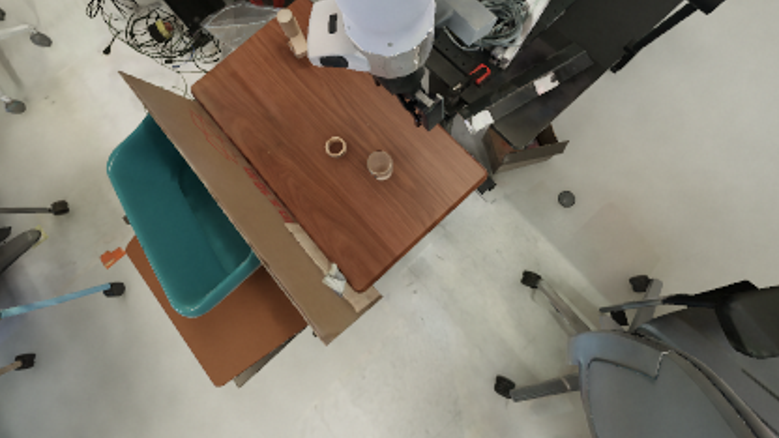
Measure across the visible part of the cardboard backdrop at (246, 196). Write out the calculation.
Actual span ~ 60.7 cm
Opposite edges: (149, 82), (354, 321)
Span in pixels = sqrt((354 - 149)**2 + (321 - 82)**2) = 315 px
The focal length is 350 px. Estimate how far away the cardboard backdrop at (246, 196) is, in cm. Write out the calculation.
Depth = focal length * actual span / span in pixels = 350 * 60.7 / 315 = 67.4 cm
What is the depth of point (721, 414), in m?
0.401
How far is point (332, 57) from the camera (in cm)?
35.4
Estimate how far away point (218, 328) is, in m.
0.807
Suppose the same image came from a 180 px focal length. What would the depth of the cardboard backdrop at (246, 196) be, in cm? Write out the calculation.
Depth = focal length * actual span / span in pixels = 180 * 60.7 / 315 = 34.7 cm
